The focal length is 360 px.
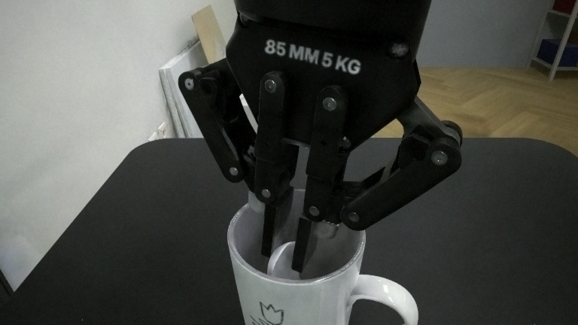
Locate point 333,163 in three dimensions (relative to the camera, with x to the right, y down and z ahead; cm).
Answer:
(1.9, 0.0, 15.1)

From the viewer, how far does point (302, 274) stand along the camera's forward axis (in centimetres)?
29.3

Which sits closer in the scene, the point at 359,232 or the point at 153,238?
the point at 359,232

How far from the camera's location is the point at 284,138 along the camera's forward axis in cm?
16.3

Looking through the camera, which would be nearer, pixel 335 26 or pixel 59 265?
pixel 335 26

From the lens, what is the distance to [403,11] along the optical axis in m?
0.113

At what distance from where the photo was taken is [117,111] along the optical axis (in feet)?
4.119

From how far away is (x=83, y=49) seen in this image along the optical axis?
3.490ft

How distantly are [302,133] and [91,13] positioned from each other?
120.8 cm

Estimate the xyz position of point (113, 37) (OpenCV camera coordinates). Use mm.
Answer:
(-598, -424, 1222)

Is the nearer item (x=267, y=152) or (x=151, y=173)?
(x=267, y=152)

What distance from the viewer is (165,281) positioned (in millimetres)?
351

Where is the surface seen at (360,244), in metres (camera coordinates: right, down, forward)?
(0.042, 0.048, 0.211)

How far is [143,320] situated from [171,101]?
147.2cm

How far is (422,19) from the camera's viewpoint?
0.411 ft

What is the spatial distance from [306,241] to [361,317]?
171 mm

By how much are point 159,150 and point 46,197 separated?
0.552m

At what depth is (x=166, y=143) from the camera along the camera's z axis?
1.976ft

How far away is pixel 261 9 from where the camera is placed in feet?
0.379

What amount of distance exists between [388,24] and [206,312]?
292mm

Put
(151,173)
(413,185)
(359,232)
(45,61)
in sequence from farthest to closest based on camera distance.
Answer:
1. (45,61)
2. (151,173)
3. (359,232)
4. (413,185)

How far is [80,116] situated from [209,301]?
0.946m

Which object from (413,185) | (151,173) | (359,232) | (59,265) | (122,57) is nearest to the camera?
(413,185)
